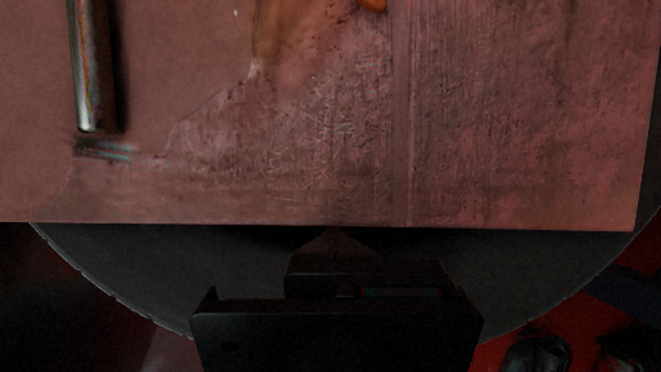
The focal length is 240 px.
Would a 30mm advance of the TCP along its approach vector fall short of the spot at pixel 633,291? Answer: yes
right shift needed to reach the spot at pixel 633,291? Answer: yes
How distant is the spot at pixel 309,23 from the gripper fingertips in millimeters? Answer: 143mm
displacement to the spot at pixel 56,52, fingertip origin, gripper axes
(in millimeters) Answer: left: 175mm, up: 124mm, forward: 13mm
In the picture from the camera on the wrist, what's the up/down difference between the spot at pixel 633,291 and the gripper's direction line in millimeters? Answer: down: 125mm
